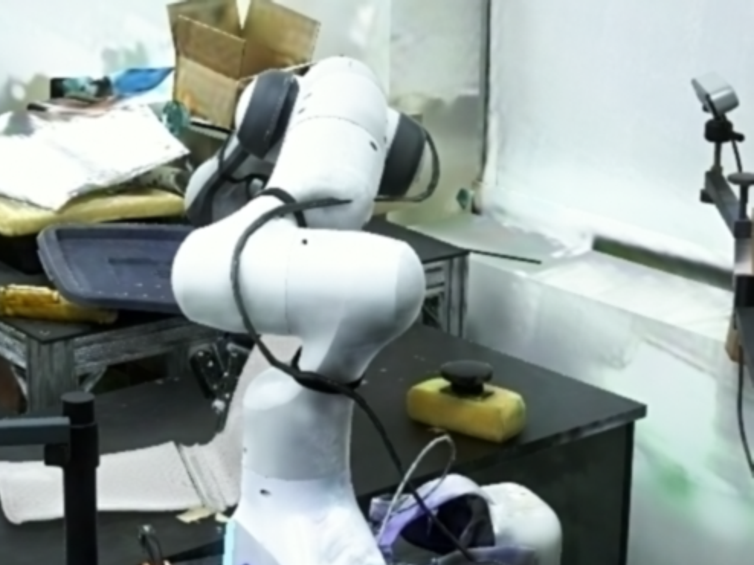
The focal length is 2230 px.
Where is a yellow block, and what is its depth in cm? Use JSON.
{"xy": [484, 405], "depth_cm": 289.2}
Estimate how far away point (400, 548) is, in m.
2.550
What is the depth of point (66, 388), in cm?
310.6
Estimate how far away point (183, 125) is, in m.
3.521
